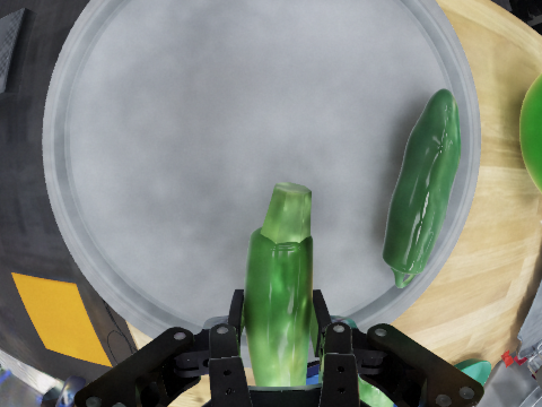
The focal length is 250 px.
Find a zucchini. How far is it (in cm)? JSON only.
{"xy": [273, 297], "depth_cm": 11.4}
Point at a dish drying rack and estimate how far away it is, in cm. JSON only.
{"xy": [530, 321], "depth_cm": 20.2}
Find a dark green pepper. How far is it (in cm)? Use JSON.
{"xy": [430, 204], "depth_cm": 12.9}
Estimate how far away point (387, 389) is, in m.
0.081
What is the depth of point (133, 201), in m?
0.153
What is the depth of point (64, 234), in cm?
14.6
